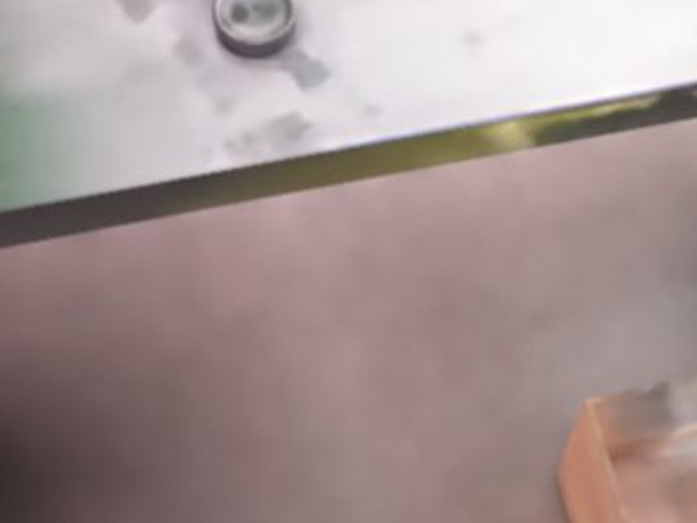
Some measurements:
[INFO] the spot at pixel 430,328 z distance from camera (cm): 115.8
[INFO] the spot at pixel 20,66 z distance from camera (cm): 46.6
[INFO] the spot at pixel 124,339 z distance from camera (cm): 115.0
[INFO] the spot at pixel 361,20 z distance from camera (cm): 47.8
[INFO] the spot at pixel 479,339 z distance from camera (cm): 115.3
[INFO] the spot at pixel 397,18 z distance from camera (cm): 47.9
